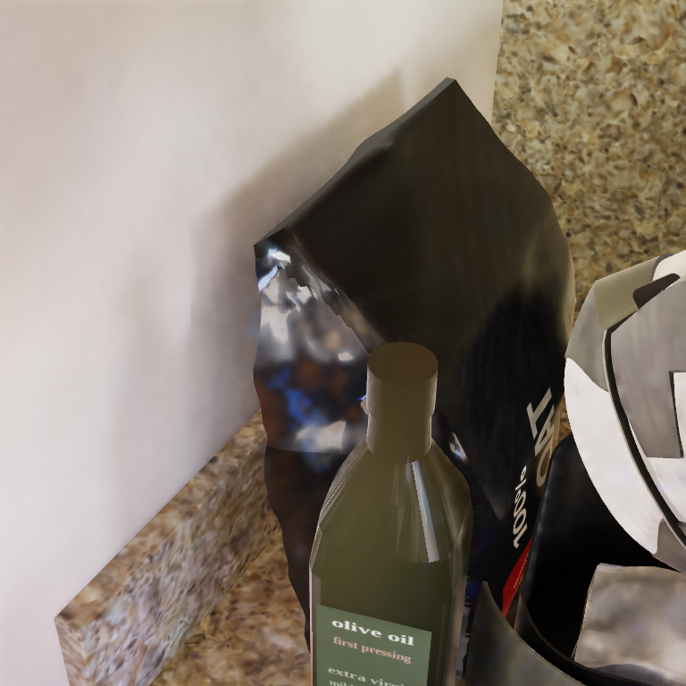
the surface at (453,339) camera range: 63.7 centimetres
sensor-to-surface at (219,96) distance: 60.6 centimetres
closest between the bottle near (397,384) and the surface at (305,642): The bottle near (397,384)
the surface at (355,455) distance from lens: 53.1 centimetres
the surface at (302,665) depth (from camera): 72.9 centimetres
